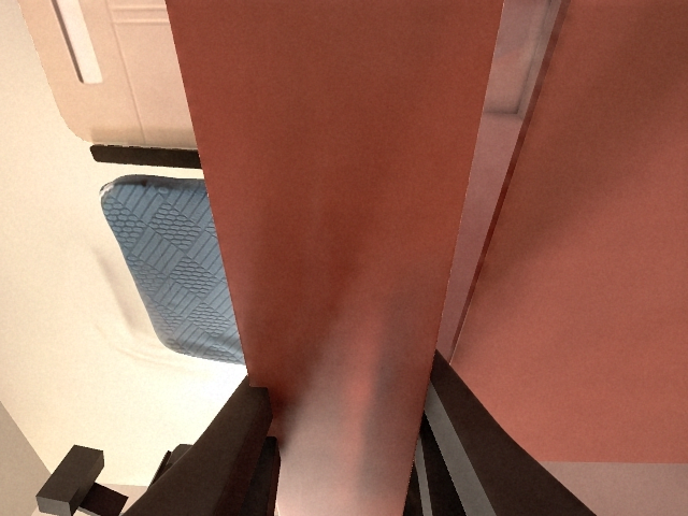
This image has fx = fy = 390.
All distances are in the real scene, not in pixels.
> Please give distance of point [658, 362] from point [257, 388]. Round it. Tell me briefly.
~0.10 m
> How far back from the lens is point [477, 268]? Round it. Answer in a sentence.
The depth is 0.08 m.
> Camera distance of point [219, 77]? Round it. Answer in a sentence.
I'd say 0.04 m.
